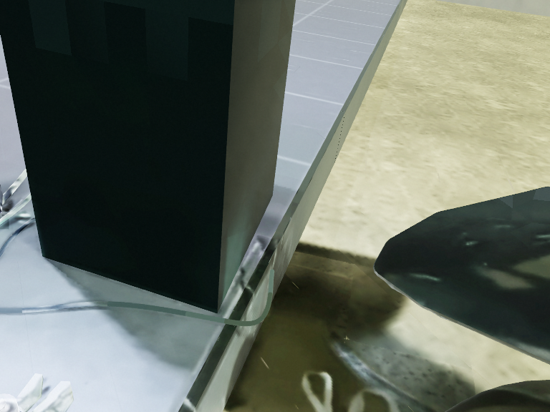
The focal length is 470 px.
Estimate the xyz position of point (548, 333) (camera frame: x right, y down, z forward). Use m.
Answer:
(0.177, 0.083, 0.307)

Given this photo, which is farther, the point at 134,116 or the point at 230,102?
the point at 134,116

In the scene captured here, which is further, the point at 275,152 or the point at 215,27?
the point at 275,152

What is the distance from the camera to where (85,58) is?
0.46 meters

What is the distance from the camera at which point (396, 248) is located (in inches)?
16.42

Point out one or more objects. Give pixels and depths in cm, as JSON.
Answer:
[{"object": "thin cable", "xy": [63, 305], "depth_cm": 55.7}]

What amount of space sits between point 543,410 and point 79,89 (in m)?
0.49

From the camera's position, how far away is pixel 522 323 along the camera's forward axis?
31.9 cm

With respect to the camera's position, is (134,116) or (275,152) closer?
(134,116)

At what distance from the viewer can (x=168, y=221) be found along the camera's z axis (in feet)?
1.74

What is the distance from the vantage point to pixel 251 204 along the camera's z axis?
0.65 metres

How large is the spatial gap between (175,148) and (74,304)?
0.772ft

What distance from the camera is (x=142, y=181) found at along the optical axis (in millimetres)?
515

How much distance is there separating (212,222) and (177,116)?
0.12m

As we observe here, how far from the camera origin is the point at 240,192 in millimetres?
563

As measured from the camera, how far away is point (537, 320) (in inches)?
12.41

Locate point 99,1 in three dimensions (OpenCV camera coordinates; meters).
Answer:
(-0.158, -0.185, 0.428)

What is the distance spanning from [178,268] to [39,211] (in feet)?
0.63
